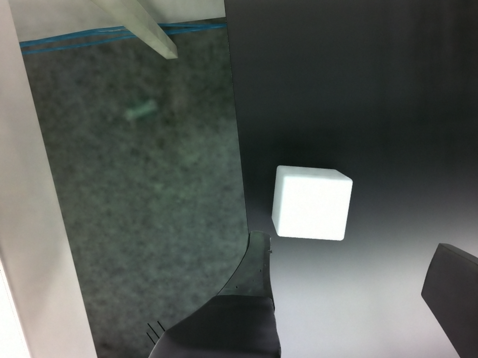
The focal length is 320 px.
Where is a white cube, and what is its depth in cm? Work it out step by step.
Pixel: (311, 205)
Endpoints: (273, 200), (348, 205)
Size in the image = sqrt((348 - 273)**2 + (205 - 200)**2) = 75 px
Physical size ~ 3.8 cm
Depth = focal length * physical size / size in the image = 320 * 3.8 / 75 = 16.2 cm
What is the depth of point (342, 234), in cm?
15.8
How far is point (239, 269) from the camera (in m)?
0.09
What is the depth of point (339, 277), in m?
0.19
